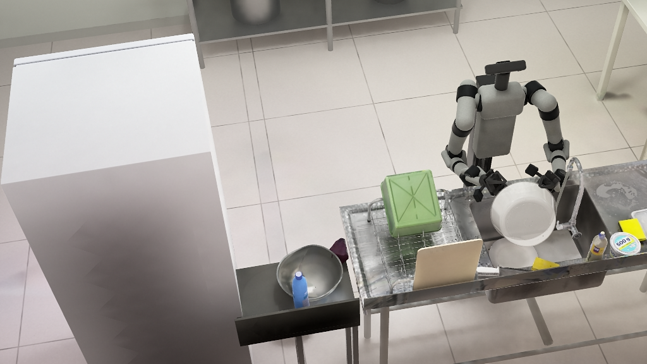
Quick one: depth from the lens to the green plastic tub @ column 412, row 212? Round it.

3.4 m

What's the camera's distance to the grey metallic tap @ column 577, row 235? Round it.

3.1 m

